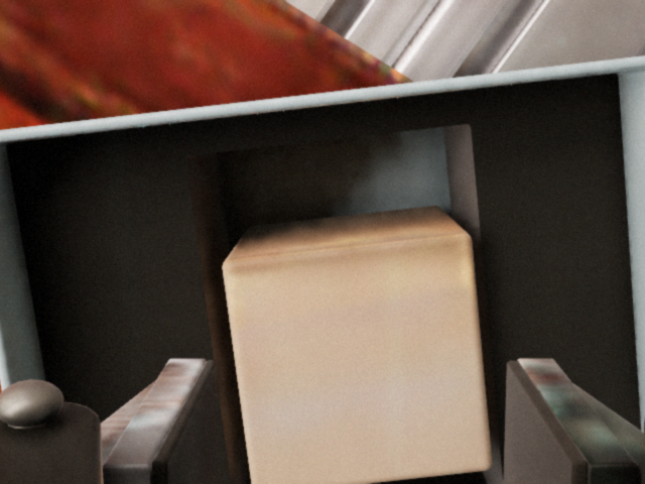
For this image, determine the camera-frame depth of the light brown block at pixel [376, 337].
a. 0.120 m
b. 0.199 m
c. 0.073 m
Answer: b.
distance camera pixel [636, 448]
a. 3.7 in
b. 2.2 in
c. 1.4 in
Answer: a.
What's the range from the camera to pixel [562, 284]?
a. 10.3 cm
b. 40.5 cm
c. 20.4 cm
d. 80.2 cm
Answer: c.
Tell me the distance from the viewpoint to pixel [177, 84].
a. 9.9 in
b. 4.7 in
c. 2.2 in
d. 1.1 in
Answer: a.
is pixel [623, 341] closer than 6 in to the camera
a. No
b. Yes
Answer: a.
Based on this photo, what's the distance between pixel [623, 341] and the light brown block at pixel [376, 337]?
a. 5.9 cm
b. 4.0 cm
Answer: a.
